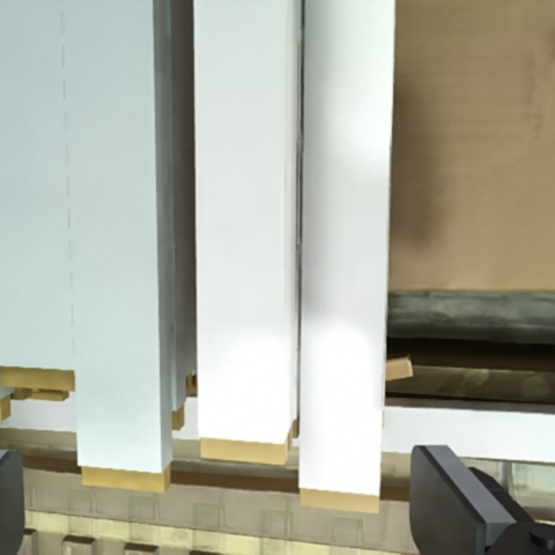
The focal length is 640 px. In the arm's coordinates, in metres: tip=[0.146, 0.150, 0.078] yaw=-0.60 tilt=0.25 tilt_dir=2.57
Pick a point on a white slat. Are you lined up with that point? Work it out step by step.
White slat: at (326, 461)
Going straight down, the gripper lands at: (238, 445)
Gap right in the picture ≈ 0.021 m
Gap up in the picture ≈ -0.010 m
Picture right, in the arm's axes = (cos(yaw), sin(yaw)) = (cos(-0.60), sin(-0.60)) = (0.825, -0.565)
Picture up, in the arm's axes = (-sin(yaw), cos(yaw)) = (0.565, 0.825)
Move = gap right × picture right + gap up × picture up = 0.021 × (0.825, -0.565) + (-0.010) × (0.565, 0.825) = (0.012, -0.020) m
Target = tip + move = (0.146, 0.150) + (0.012, -0.020) = (0.158, 0.130) m
Distance to move = √(0.012² + (-0.020)²) = 0.023 m
Lined up (within 0.02 m)? 0.023 ≥ 0.02, so no
